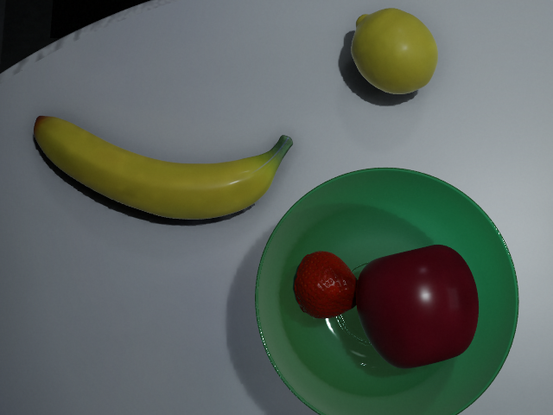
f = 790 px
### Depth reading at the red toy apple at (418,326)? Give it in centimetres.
45.8cm

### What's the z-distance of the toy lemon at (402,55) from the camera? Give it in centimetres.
50.9cm

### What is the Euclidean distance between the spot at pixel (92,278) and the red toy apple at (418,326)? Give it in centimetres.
23.3cm

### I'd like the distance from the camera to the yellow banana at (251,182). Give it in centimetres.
52.3cm

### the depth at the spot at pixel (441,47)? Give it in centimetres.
56.1cm

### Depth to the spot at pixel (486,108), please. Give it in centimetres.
55.2cm

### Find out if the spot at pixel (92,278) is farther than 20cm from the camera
yes

